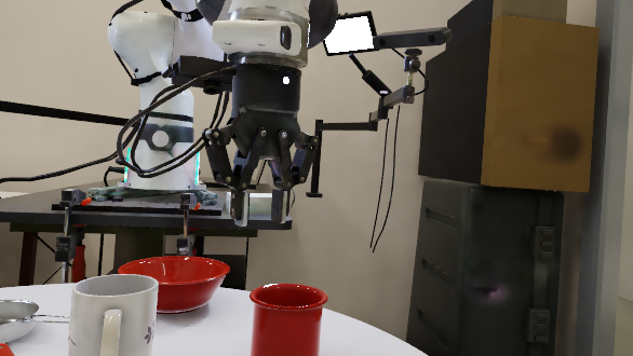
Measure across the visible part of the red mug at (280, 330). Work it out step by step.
Real size ≈ 7.8 cm
Edge pixels: (251, 330), (320, 330)
Size in the image = 320 - 251 = 69 px
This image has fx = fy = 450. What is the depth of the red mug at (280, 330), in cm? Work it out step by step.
Depth = focal length · real size / size in the image = 450 · 7.8 / 69 = 50.9 cm
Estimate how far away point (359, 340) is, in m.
0.611
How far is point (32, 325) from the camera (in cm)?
56.5
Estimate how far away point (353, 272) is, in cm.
210.1
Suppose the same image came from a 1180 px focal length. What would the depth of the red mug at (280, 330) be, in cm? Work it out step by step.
Depth = focal length · real size / size in the image = 1180 · 7.8 / 69 = 133.4 cm
